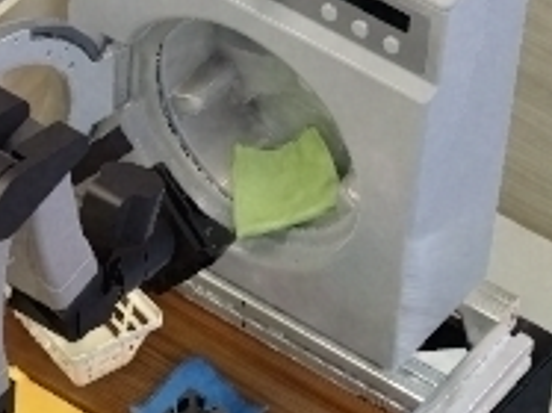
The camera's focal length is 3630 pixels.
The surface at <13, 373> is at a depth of 3.18 m.
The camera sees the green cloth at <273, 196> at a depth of 3.33 m.
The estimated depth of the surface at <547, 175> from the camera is 3.59 m.
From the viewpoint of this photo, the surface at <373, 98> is 3.07 m away.
